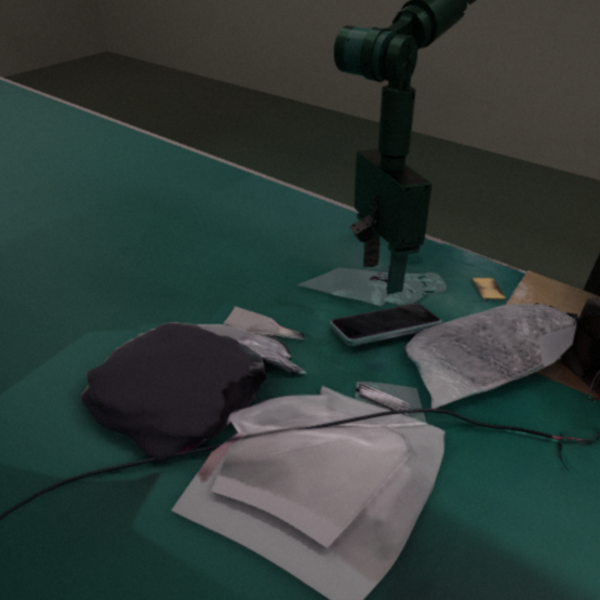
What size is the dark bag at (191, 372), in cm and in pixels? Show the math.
Physical size ~ 19.9 cm
Opposite edges: (115, 431), (234, 339)
Size in pixels = sqrt((234 - 115)**2 + (431 - 339)**2) = 150 px
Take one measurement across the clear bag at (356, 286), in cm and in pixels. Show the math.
Physical size ~ 24.7 cm
Opposite edges: (300, 283), (443, 291)
Size in pixels = sqrt((443 - 300)**2 + (291 - 283)**2) = 143 px
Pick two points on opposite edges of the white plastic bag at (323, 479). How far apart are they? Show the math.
Physical size ~ 24.0 cm
Opposite edges: (235, 429), (411, 530)
Size in pixels = sqrt((411 - 235)**2 + (530 - 429)**2) = 203 px
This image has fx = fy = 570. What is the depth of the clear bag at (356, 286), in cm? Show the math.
Distance = focal length * physical size / size in pixels = 570 * 24.7 / 143 = 98.5 cm
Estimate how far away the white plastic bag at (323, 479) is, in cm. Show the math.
Distance = focal length * physical size / size in pixels = 570 * 24.0 / 203 = 67.4 cm
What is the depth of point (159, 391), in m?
0.683
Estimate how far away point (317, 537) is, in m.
0.585
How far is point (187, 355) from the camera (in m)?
0.732
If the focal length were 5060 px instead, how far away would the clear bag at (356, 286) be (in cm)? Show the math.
Distance = focal length * physical size / size in pixels = 5060 * 24.7 / 143 = 874.0 cm
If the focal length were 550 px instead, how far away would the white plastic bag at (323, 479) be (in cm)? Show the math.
Distance = focal length * physical size / size in pixels = 550 * 24.0 / 203 = 65.0 cm
